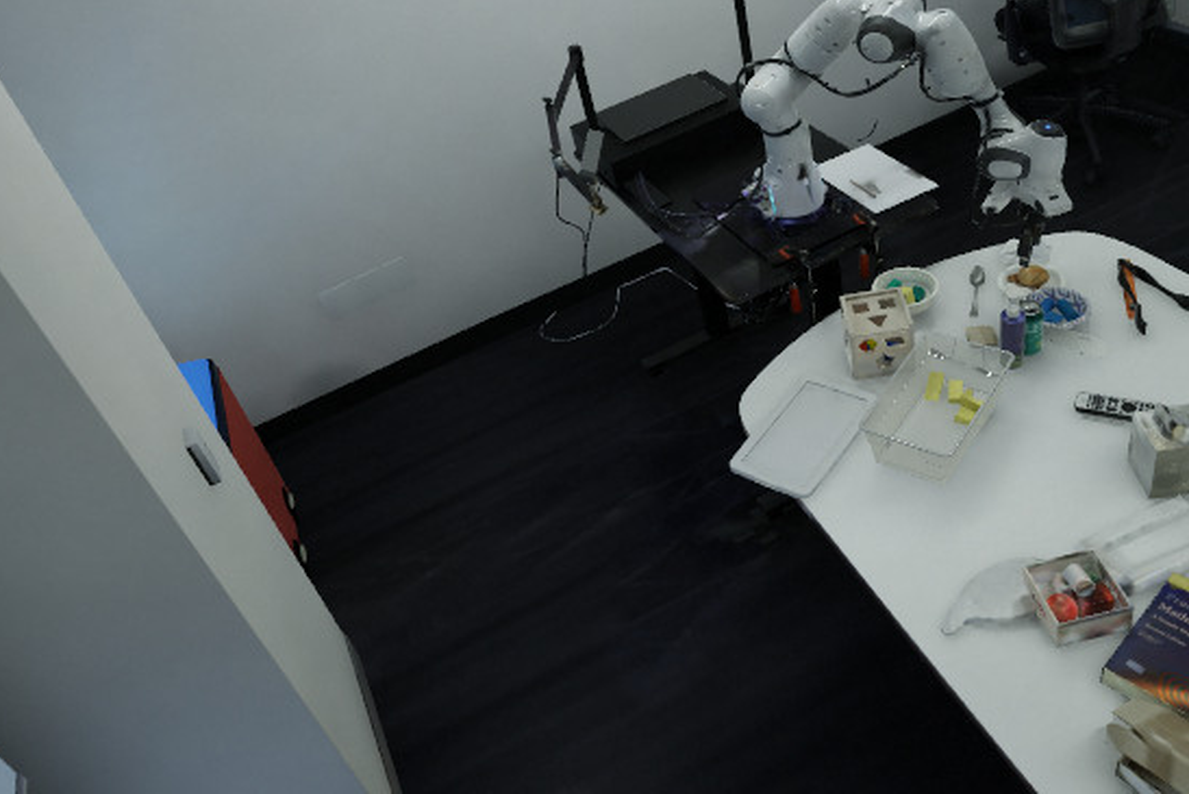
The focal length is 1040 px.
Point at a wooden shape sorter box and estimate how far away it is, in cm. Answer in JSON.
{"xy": [890, 316], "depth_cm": 231.6}
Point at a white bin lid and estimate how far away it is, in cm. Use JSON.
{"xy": [809, 442], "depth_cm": 224.1}
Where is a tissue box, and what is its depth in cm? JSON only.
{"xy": [1157, 453], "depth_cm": 187.6}
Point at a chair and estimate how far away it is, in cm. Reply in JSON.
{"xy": [1096, 9], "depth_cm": 374.3}
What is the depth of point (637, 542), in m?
3.11
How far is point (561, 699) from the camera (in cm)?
274.6
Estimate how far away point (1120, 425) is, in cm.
210.6
